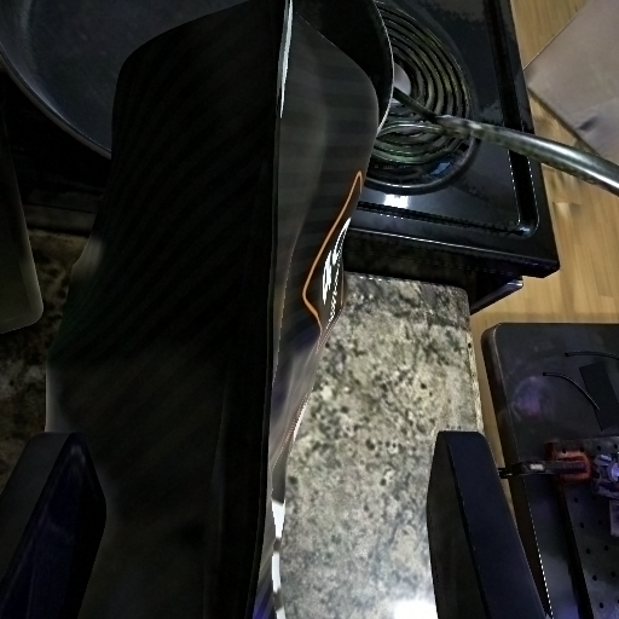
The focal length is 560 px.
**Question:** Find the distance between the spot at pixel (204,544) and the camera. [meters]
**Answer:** roughly 0.096 m

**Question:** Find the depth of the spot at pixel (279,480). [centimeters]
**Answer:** roughly 26.3 cm

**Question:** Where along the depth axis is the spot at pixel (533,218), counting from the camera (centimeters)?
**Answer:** roughly 49.0 cm

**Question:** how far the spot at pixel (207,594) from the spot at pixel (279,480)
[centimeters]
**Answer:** roughly 17.4 cm

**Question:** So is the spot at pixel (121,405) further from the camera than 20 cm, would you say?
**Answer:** no

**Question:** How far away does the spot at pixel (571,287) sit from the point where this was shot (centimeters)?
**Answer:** roughly 186.1 cm

